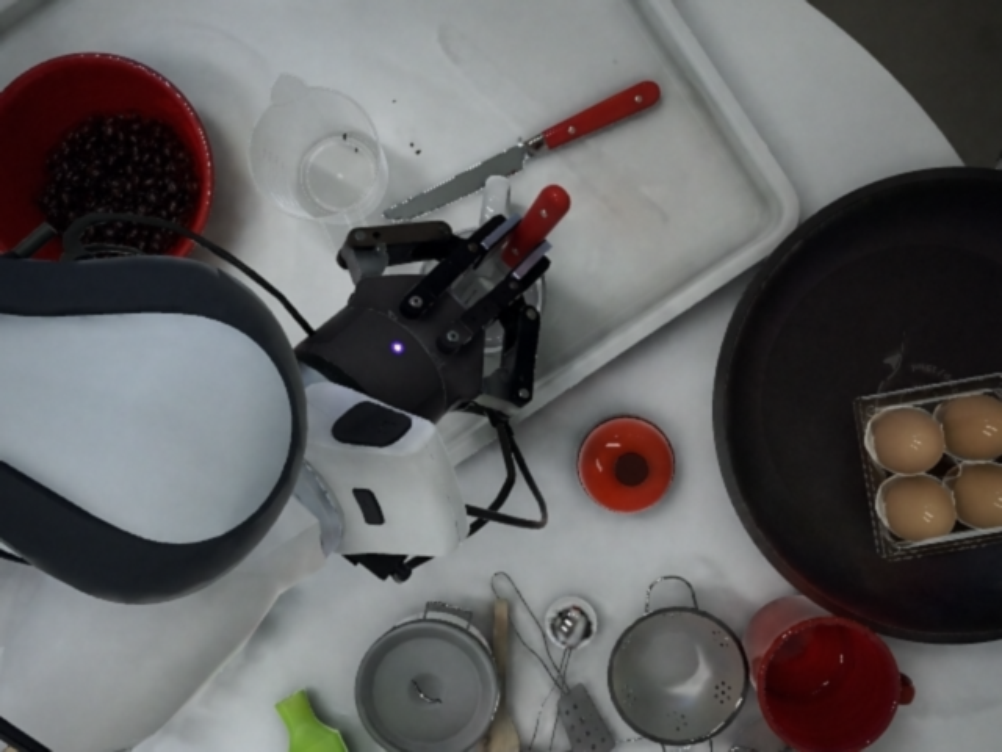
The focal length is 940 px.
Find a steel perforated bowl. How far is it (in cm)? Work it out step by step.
Position in the image: (669, 663)
Endpoints: (624, 630), (740, 712)
Apparent span = sqrt((740 - 624)^2 + (712 - 630)^2) = 142 px
Actual span: about 9.7 cm
Distance = focal length * actual span / apparent span = 940 * 9.7 / 142 = 64.2 cm
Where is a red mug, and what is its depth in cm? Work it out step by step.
Position in the image: (854, 685)
Endpoints: (768, 723), (865, 626)
Apparent span = sqrt((865 - 768)^2 + (723 - 626)^2) = 137 px
Actual span: about 8.7 cm
Distance = focal length * actual span / apparent span = 940 * 8.7 / 137 = 59.7 cm
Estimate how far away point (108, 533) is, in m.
0.245
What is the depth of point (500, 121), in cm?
66.2
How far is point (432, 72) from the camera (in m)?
0.662
